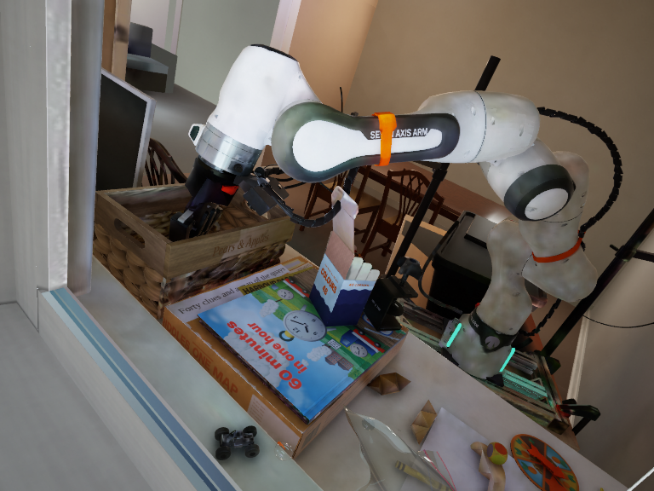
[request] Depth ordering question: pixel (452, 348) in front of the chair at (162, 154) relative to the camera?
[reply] yes
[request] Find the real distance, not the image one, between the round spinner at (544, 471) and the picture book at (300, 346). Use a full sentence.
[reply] The round spinner at (544, 471) and the picture book at (300, 346) are 38.8 cm apart.
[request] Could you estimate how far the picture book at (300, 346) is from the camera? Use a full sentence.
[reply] The picture book at (300, 346) lies at roughly 51.7 cm from the camera.
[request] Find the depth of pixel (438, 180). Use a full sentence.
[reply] In this image, the depth of pixel (438, 180) is roughly 118.3 cm.
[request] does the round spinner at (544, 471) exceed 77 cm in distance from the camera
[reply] no
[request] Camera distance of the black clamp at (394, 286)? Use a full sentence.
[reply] The image puts the black clamp at (394, 286) at a depth of 59.7 cm.
